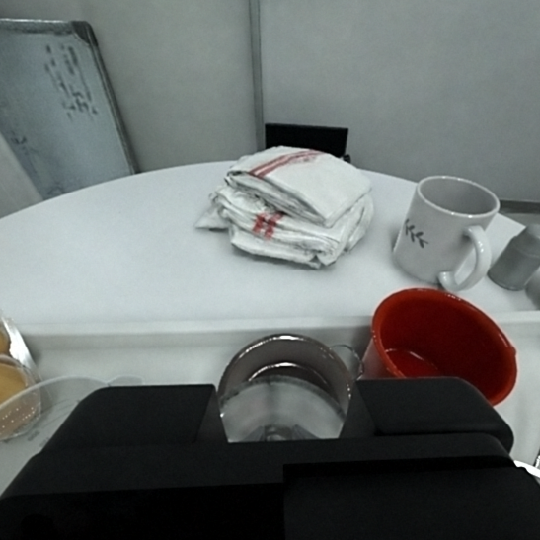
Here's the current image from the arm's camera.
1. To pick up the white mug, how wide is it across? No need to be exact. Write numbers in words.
nine centimetres
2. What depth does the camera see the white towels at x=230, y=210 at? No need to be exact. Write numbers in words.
thirty-six centimetres
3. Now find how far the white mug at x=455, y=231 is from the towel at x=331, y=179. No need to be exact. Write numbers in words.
sixteen centimetres
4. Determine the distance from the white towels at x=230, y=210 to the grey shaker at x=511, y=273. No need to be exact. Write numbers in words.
thirty-three centimetres
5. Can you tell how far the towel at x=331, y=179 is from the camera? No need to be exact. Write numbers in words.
thirty-seven centimetres
